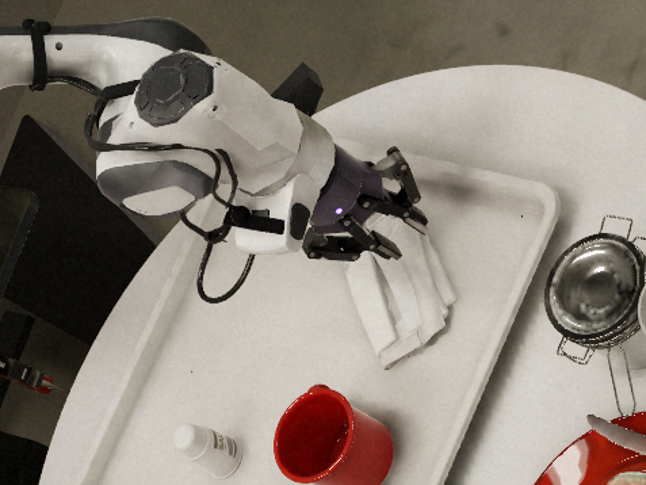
Q1. Figure out whether the spot at (x=532, y=26) or the red mug at (x=321, y=454) is nearer the camera.
A1. The red mug at (x=321, y=454).

Q2. closer to camera: the spot at (x=555, y=447) or the spot at (x=230, y=2)?
A2. The spot at (x=555, y=447) is in front.

Q3. Please estimate how far the spot at (x=364, y=138) lies from the white bottle at (x=228, y=451).
A3. That's roughly 0.36 m.

